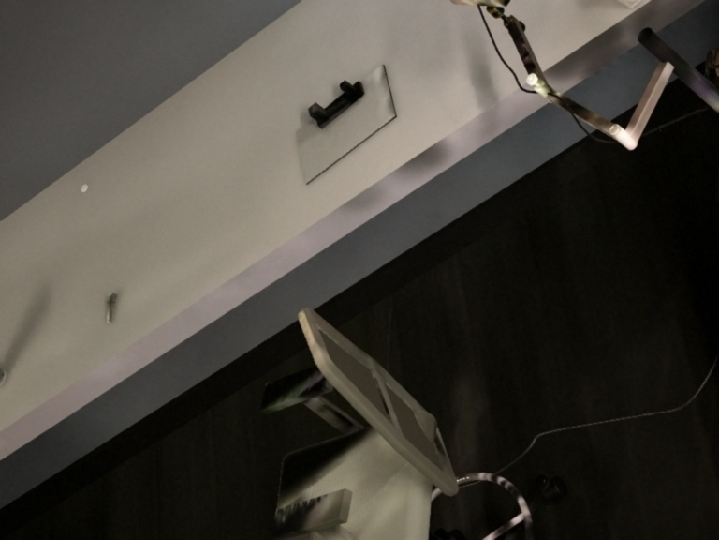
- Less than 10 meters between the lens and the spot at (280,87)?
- Yep
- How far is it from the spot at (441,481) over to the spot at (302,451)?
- Just about 0.53 meters.
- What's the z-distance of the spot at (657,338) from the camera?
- It's roughly 5.34 meters from the lens.
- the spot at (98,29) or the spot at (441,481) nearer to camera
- That would be the spot at (441,481).
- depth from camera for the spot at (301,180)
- Depth: 4.89 meters.
